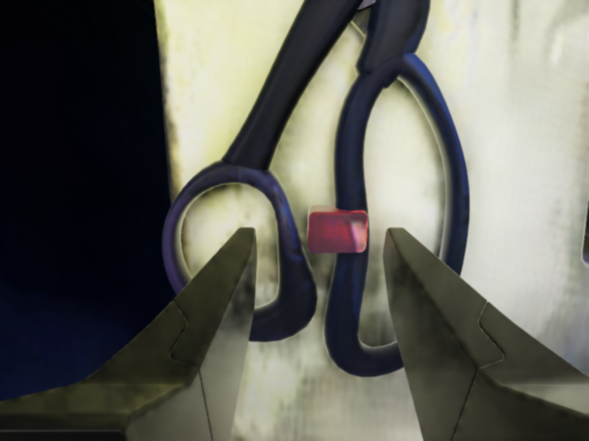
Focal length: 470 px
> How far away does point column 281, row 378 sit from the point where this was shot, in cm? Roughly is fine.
Around 14 cm.
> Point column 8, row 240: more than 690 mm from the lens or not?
No.
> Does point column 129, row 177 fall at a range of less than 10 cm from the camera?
No.
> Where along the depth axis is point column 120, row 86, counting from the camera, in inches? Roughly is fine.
Around 13 in.
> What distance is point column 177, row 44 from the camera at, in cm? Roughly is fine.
Around 12 cm.
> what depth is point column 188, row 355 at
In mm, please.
Around 74 mm.
